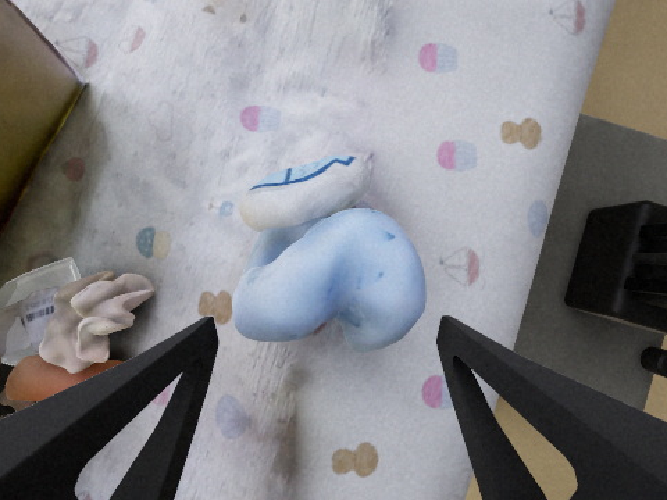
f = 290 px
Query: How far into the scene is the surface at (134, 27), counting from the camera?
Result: 200 millimeters
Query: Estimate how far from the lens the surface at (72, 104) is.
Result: 205 millimeters
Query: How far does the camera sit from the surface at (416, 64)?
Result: 191 millimeters
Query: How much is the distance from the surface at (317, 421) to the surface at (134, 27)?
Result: 282 millimeters
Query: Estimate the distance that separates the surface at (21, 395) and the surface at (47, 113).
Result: 172 millimeters
